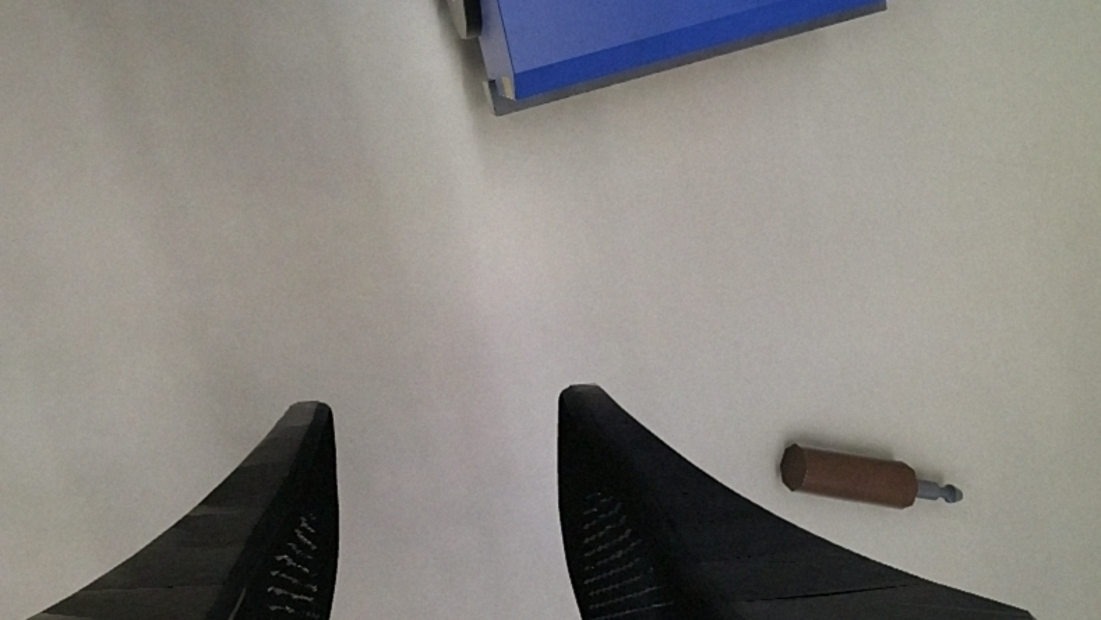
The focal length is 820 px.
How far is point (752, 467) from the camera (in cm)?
26.3
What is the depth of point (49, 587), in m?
0.253
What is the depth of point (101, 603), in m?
0.068
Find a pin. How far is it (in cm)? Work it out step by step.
Location: (874, 474)
Edge pixels: (780, 465), (962, 495)
Size in the image = sqrt((962 - 780)^2 + (495 - 465)^2) = 184 px
Actual size: about 5.9 cm
Distance = focal length * actual size / size in the image = 820 * 5.9 / 184 = 26.3 cm
